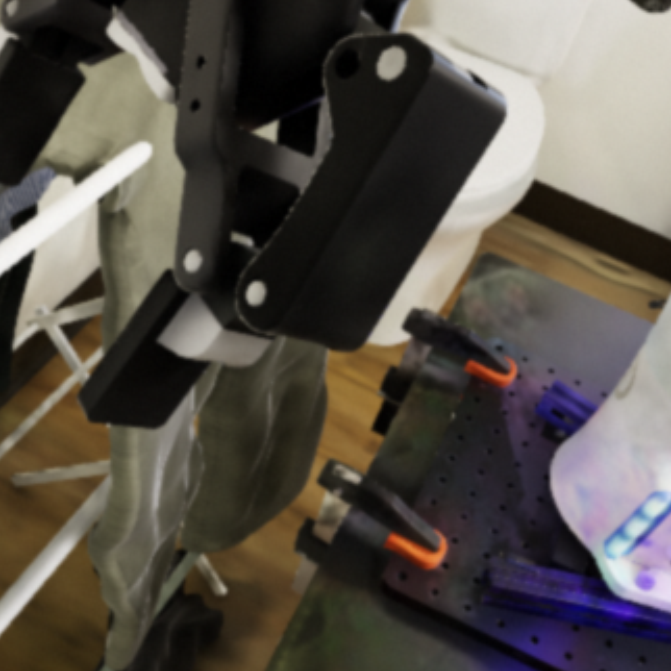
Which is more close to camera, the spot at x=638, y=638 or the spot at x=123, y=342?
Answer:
the spot at x=123, y=342
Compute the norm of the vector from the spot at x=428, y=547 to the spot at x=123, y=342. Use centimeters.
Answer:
59 centimetres
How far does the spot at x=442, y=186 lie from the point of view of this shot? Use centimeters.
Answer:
20 centimetres
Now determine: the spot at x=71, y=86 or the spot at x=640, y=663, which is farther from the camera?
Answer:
the spot at x=640, y=663
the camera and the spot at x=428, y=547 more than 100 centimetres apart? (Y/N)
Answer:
N
